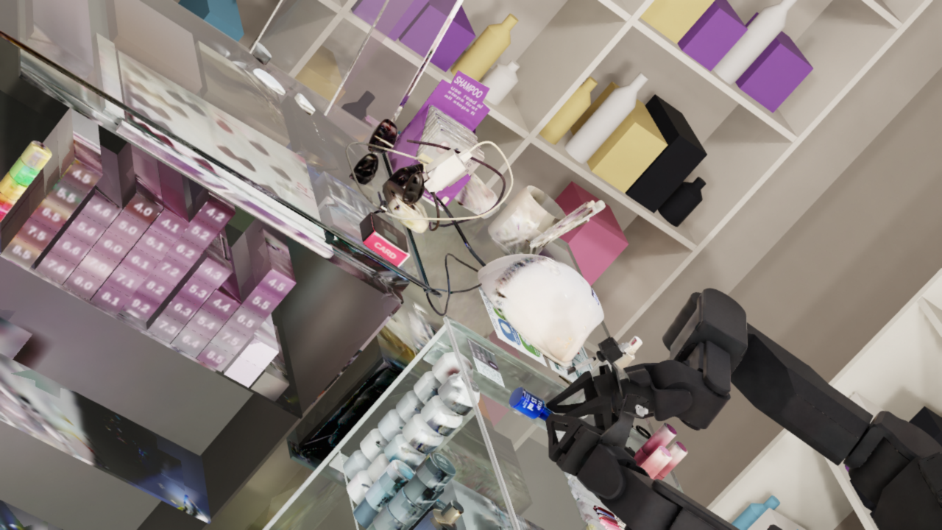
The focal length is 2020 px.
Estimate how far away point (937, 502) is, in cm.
293.4
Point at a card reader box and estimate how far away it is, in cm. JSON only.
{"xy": [388, 245], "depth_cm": 297.0}
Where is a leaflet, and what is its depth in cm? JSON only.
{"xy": [515, 338], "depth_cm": 310.7}
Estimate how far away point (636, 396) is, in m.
2.680
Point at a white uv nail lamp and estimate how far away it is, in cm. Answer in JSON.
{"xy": [535, 308], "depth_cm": 313.1}
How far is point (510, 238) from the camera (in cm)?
338.7
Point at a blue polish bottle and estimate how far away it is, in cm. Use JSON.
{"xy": [528, 408], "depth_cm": 285.8}
